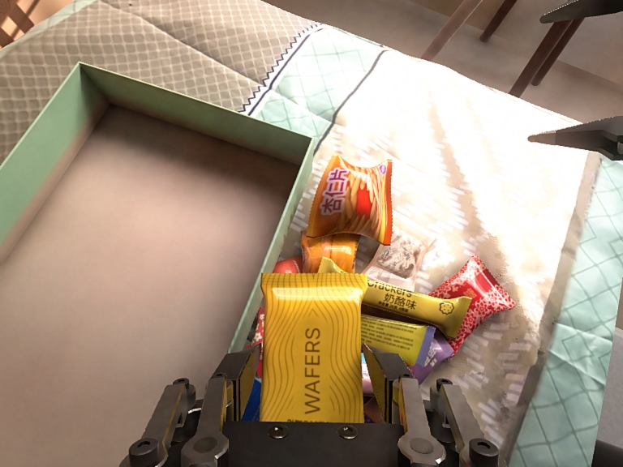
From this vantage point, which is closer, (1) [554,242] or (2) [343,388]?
(2) [343,388]

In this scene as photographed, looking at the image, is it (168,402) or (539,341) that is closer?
(168,402)

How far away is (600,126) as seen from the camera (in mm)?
153

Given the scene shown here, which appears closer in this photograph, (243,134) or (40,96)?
(243,134)

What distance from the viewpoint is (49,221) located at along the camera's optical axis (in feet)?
0.96

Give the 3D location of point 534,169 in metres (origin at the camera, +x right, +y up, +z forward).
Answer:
(0.228, 0.066, 0.334)

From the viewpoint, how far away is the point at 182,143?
322mm

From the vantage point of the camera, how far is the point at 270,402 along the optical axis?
0.17m

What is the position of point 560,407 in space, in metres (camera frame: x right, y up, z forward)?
(0.202, -0.142, 0.266)

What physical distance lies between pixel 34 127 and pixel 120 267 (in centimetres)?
13.3

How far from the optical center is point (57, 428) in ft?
0.80

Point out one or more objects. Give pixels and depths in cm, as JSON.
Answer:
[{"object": "red floral packet", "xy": [476, 272], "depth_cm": 28.3}, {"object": "yellow wavy biscuit packet", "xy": [320, 311], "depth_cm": 18.5}, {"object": "stool", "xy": [561, 30], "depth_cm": 64.1}]

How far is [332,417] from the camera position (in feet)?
0.55

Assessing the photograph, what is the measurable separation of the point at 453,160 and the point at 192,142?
26.2 centimetres

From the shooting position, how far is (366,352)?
0.18 m

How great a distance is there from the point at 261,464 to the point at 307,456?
1.2cm

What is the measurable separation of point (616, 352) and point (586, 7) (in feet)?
1.65

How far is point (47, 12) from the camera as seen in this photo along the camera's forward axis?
0.38 metres
